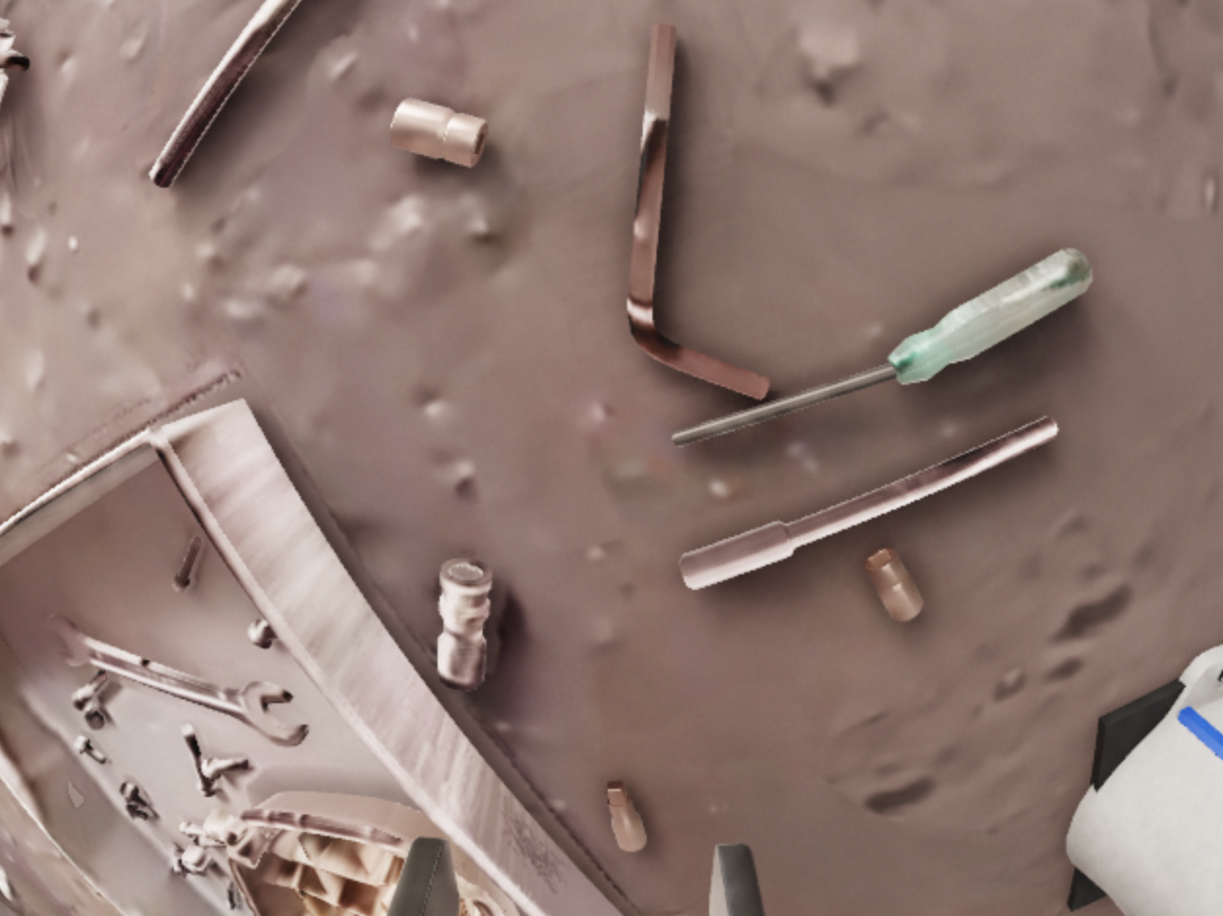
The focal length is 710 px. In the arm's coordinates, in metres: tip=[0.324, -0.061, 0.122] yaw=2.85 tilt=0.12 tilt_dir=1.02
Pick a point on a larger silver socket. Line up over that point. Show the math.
Larger silver socket: pixel (469, 659)
Spot straight below the gripper: (611, 570)
Offset right in the image ≈ -0.047 m
Offset up in the image ≈ -0.028 m
Image right, in the arm's axes = (cos(yaw), sin(yaw)) = (cos(2.85), sin(2.85)) = (-0.958, 0.287)
Image up, in the arm's axes = (-sin(yaw), cos(yaw)) = (-0.287, -0.958)
Move = offset right × image right + offset up × image up = -0.047 × (-0.958, 0.287) + (-0.028) × (-0.287, -0.958) = (0.053, 0.013) m
New position = tip + move = (0.324, -0.061) + (0.053, 0.013) = (0.377, -0.048) m
Distance to move = √(0.053² + 0.013²) = 0.055 m
Lined up to begin with (within 0.02 m)? 0.055 ≥ 0.02, so no
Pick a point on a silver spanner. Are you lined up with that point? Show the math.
Silver spanner: pixel (133, 668)
Spot straight below the gripper: (611, 570)
Offset right in the image ≈ -0.212 m
Offset up in the image ≈ -0.067 m
Image right, in the arm's axes = (cos(yaw), sin(yaw)) = (cos(2.85), sin(2.85)) = (-0.958, 0.287)
Image up, in the arm's axes = (-sin(yaw), cos(yaw)) = (-0.287, -0.958)
Move = offset right × image right + offset up × image up = -0.212 × (-0.958, 0.287) + (-0.067) × (-0.287, -0.958) = (0.222, 0.003) m
New position = tip + move = (0.324, -0.061) + (0.222, 0.003) = (0.546, -0.058) m
Distance to move = √(0.222² + 0.003²) = 0.222 m
Lined up (within 0.02 m)? 0.222 ≥ 0.02, so no
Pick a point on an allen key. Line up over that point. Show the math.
Allen key: pixel (651, 124)
Spot straight below the gripper: (611, 570)
Offset right in the image ≈ 0.011 m
Offset up in the image ≈ 0.140 m
Image right, in the arm's axes = (cos(yaw), sin(yaw)) = (cos(2.85), sin(2.85)) = (-0.958, 0.287)
Image up, in the arm's axes = (-sin(yaw), cos(yaw)) = (-0.287, -0.958)
Move = offset right × image right + offset up × image up = 0.011 × (-0.958, 0.287) + 0.140 × (-0.287, -0.958) = (-0.051, -0.131) m
New position = tip + move = (0.324, -0.061) + (-0.051, -0.131) = (0.273, -0.192) m
Distance to move = √((-0.051)² + (-0.131)²) = 0.141 m
Lined up to begin with (within 0.02 m)? 0.141 ≥ 0.02, so no
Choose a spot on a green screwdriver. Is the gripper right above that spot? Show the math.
Green screwdriver: pixel (1075, 276)
Spot straight below the gripper: (611, 570)
Offset right in the image ≈ 0.142 m
Offset up in the image ≈ 0.102 m
Image right, in the arm's axes = (cos(yaw), sin(yaw)) = (cos(2.85), sin(2.85)) = (-0.958, 0.287)
Image up, in the arm's axes = (-sin(yaw), cos(yaw)) = (-0.287, -0.958)
Move = offset right × image right + offset up × image up = 0.142 × (-0.958, 0.287) + 0.102 × (-0.287, -0.958) = (-0.165, -0.057) m
New position = tip + move = (0.324, -0.061) + (-0.165, -0.057) = (0.159, -0.118) m
Distance to move = √((-0.165)² + (-0.057)²) = 0.175 m
Lined up (within 0.02 m)? 0.175 ≥ 0.02, so no
